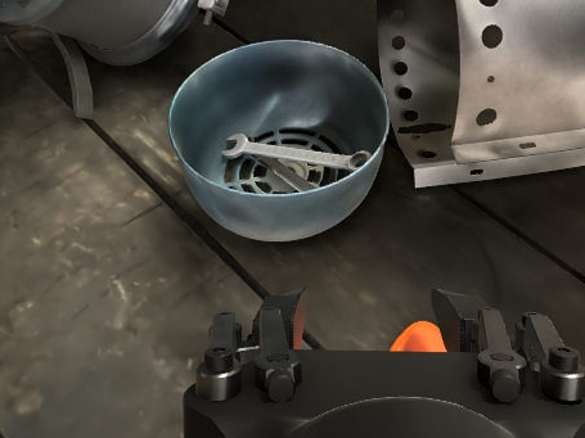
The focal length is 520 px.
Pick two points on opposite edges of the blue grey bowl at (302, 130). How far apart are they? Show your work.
True size ≈ 13.8 cm
Endpoints: (183, 175), (386, 99)
Apparent size = √((386 - 183)² + (175 - 99)²) = 217 px
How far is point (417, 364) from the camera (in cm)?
13.3
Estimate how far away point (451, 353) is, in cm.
14.0
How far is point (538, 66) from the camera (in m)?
0.28
